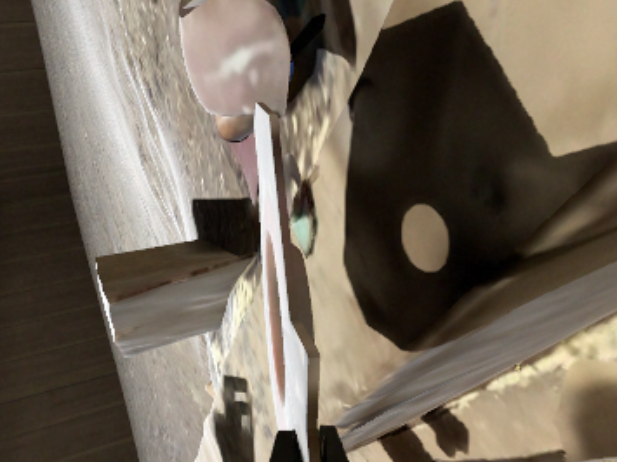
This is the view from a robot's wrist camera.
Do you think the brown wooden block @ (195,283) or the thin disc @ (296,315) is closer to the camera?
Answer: thin disc
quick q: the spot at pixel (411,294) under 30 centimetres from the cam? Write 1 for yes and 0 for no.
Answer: 1
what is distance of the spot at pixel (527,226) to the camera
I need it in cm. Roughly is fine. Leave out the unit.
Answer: 12
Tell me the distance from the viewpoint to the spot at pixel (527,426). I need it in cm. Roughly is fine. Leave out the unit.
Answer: 39
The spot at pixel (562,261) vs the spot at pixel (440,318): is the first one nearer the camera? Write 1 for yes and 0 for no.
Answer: 1
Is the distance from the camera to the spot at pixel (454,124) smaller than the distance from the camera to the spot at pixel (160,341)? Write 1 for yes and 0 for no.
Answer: 1
